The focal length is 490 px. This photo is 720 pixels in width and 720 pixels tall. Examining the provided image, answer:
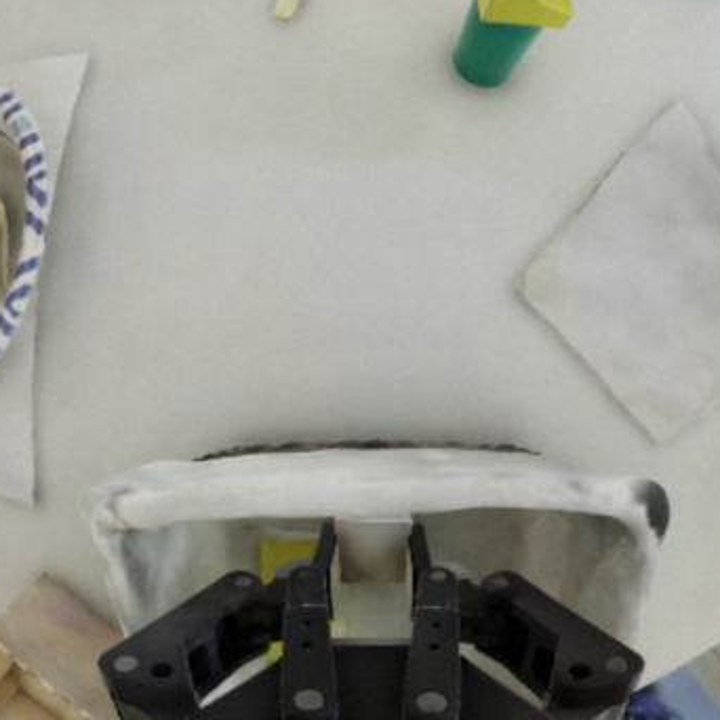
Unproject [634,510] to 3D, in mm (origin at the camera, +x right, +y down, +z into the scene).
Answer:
(78, 42, 118)

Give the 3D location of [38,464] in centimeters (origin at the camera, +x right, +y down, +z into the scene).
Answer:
(-17.4, 5.4, 21.9)

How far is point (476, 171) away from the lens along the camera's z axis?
0.643ft

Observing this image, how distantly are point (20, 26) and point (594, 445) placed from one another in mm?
388

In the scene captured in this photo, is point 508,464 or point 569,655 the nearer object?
point 569,655

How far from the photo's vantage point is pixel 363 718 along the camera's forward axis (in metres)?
0.08

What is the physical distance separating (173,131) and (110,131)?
3.5 cm

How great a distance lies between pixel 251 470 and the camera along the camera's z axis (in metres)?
0.14

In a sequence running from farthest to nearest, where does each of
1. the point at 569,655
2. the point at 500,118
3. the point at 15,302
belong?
the point at 500,118 → the point at 15,302 → the point at 569,655

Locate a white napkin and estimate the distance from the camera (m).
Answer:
(643, 255), 0.197 m

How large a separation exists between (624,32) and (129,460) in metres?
0.33

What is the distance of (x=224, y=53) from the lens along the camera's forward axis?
0.19m

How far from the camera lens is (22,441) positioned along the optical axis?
21.5 centimetres

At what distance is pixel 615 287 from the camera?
19.9 centimetres

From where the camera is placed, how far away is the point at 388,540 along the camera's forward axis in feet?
0.56

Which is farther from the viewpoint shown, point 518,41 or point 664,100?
point 664,100

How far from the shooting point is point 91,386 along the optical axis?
8.36 inches

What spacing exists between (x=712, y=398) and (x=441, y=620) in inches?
7.62
